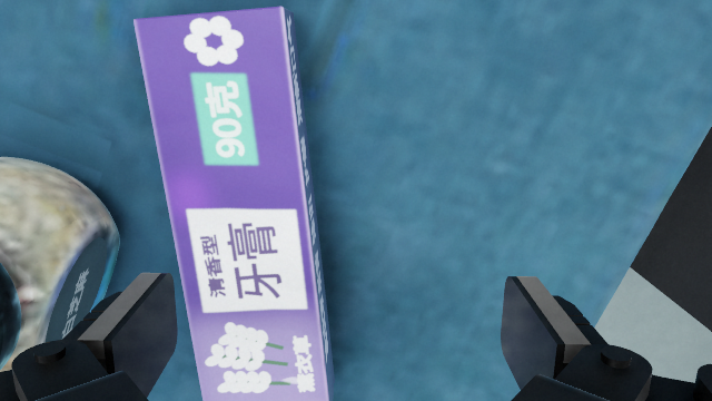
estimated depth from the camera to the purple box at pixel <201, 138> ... 22.8 cm
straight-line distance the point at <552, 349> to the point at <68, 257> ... 18.9 cm
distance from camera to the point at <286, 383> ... 25.8 cm
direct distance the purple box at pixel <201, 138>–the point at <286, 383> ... 11.7 cm
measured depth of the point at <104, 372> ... 9.5 cm
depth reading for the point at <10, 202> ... 21.1 cm
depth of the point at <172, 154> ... 23.0 cm
